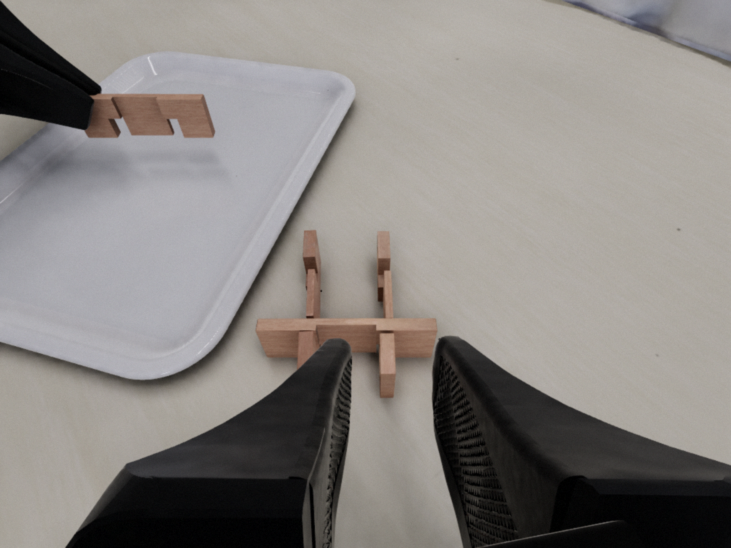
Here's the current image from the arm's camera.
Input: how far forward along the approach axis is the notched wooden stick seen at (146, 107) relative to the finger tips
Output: 15.7 cm
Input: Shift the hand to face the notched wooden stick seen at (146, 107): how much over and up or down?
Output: Left 13.1 cm, then up 7.5 cm
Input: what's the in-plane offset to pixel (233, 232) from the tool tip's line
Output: Left 8.1 cm, then up 0.8 cm
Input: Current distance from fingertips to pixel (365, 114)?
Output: 24.4 cm
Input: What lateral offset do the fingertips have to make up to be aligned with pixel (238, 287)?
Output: Left 6.8 cm
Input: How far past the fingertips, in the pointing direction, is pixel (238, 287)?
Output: 8.9 cm
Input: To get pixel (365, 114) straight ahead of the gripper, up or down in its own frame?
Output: Up
